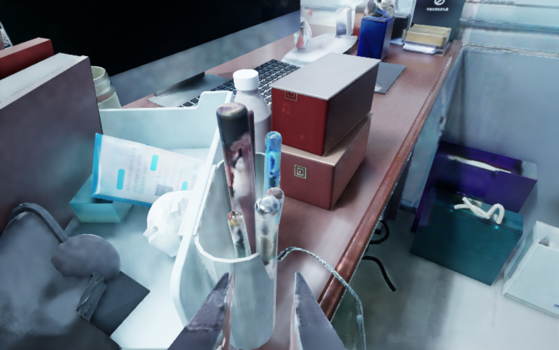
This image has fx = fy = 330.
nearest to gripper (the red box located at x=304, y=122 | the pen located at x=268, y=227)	the pen
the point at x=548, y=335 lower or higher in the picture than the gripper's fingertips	lower
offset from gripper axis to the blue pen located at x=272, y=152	right 2 mm, then up 13 mm
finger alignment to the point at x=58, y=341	left 103 mm, then down 68 mm
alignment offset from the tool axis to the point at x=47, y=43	left 174 mm, then up 44 mm
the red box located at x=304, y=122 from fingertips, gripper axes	right 33 mm, then down 57 mm, then forward 293 mm
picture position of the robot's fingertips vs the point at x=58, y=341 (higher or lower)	higher
